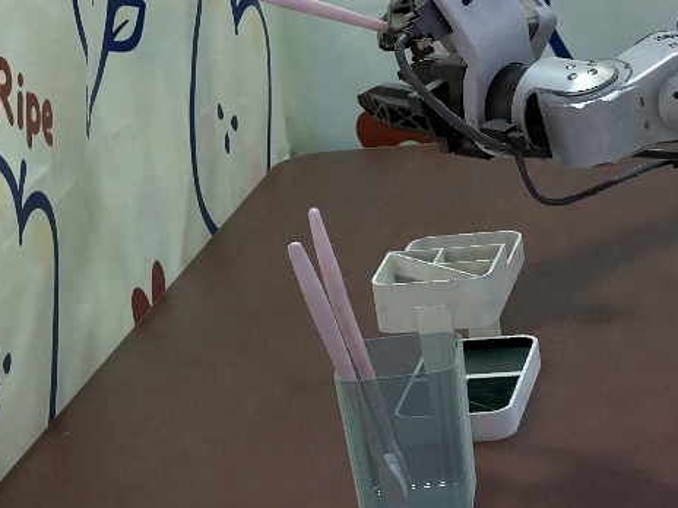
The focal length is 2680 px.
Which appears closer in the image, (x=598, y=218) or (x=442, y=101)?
(x=442, y=101)

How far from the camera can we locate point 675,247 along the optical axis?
2.085 metres

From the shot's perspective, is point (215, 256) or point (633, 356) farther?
point (215, 256)

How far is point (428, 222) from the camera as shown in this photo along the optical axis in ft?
7.374

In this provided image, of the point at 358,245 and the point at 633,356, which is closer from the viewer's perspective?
the point at 633,356

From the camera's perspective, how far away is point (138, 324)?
82.32 inches

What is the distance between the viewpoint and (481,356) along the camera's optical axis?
186.9 cm

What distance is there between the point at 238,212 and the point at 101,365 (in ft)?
1.266

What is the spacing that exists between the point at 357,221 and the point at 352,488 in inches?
24.01

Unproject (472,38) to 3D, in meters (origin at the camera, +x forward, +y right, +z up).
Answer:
(1.561, 0.078, 0.126)

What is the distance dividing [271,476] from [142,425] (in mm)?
161

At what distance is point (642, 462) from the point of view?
1.672 meters

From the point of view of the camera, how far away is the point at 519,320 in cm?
196.9

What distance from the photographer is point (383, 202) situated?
232.8 cm

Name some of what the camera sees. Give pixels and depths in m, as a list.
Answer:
- white toothbrush holder [471,278]: 1.721 m

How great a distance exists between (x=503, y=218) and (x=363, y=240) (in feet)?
0.388

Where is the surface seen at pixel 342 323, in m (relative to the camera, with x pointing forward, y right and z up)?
(1.645, 0.002, -0.043)

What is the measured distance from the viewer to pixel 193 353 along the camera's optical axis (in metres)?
2.003
